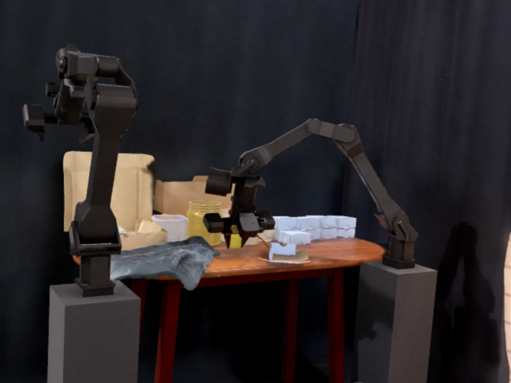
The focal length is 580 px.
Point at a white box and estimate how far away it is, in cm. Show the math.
Position in the image: (302, 239)
Edges: (277, 238), (310, 238)
Apparent size = 310 - 277 = 33 px
Physical size ≈ 9.8 cm
Depth = focal length · physical size / apparent size = 580 · 9.8 / 33 = 172.2 cm
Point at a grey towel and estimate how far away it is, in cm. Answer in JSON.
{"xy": [184, 254], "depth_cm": 135.0}
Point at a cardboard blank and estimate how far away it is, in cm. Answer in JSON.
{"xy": [283, 252], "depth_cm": 154.5}
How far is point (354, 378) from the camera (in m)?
1.566
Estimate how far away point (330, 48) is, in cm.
207.4
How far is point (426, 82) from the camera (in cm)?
182.5
